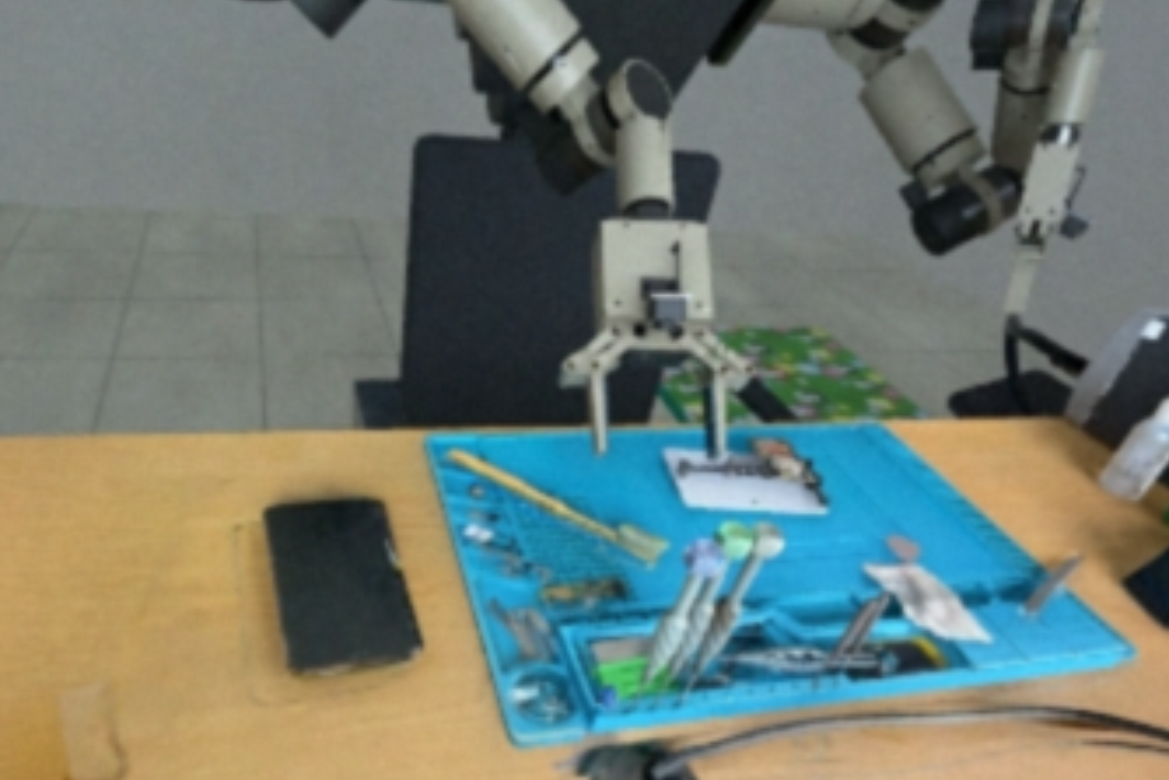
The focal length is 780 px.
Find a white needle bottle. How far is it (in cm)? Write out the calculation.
Pixel: (1142, 459)
Edges: (1113, 495), (1164, 427)
Size in the image = sqrt((1164 - 1113)^2 + (495 - 427)^2) = 85 px
True size ≈ 7.2 cm
Distance = focal length * true size / size in the image = 780 * 7.2 / 85 = 66.1 cm
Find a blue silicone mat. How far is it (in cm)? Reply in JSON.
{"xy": [950, 533], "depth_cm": 64.0}
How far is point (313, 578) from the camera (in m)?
0.494
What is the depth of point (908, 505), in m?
0.666
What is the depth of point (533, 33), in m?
0.623
